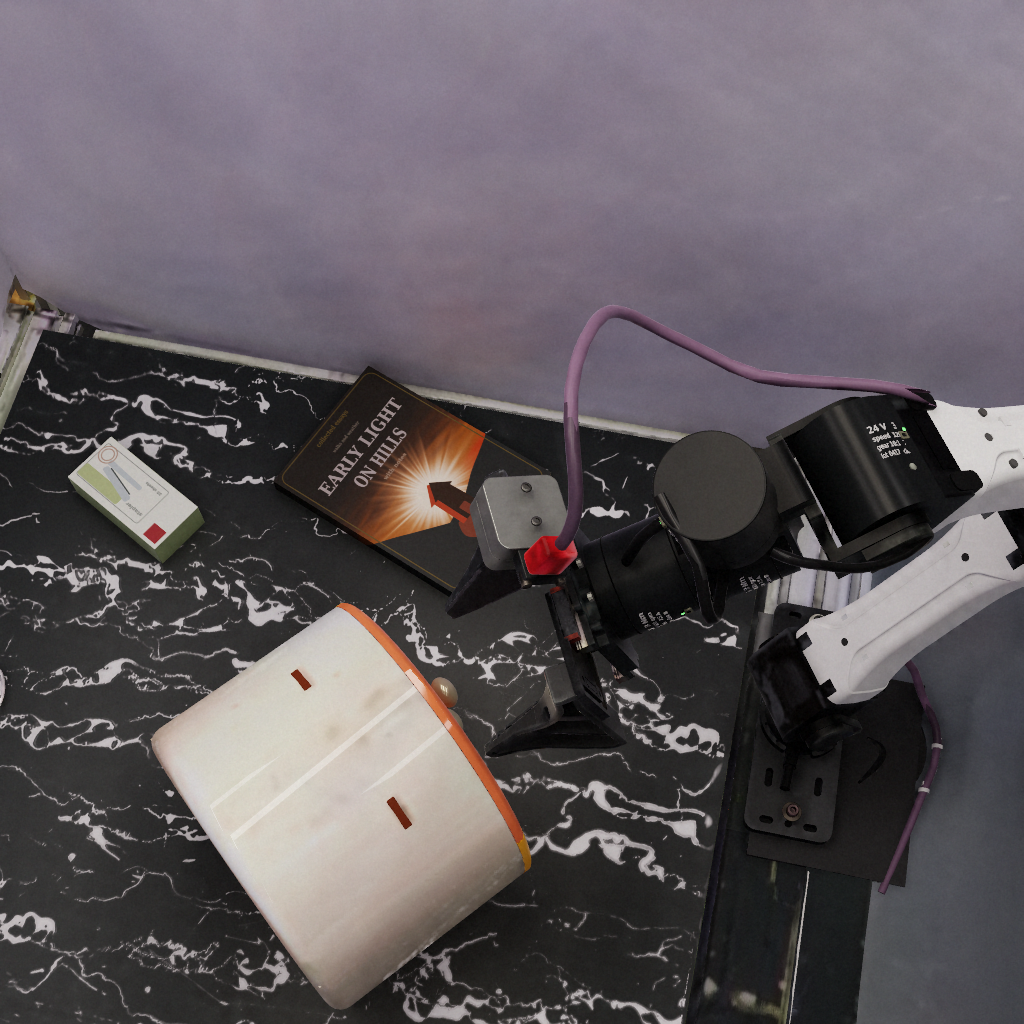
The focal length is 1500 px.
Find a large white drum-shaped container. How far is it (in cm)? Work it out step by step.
Location: (354, 737)
Edge pixels: (260, 659), (447, 931)
Apparent size = √((447 − 260)² + (931 − 659)²) = 330 px
Physical size ≈ 22.9 cm
Distance = focal length × physical size ÷ apparent size = 1500 × 22.9 ÷ 330 = 104.1 cm
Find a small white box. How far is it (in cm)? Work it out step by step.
Location: (167, 515)
Edge pixels: (87, 458), (185, 540)
Apparent size = √((185 − 87)² + (540 − 458)²) = 128 px
Physical size ≈ 11.6 cm
Distance = focal length × physical size ÷ apparent size = 1500 × 11.6 ÷ 128 = 135.9 cm
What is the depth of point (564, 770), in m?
1.243
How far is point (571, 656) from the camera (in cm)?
76.4
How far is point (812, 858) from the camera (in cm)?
120.8
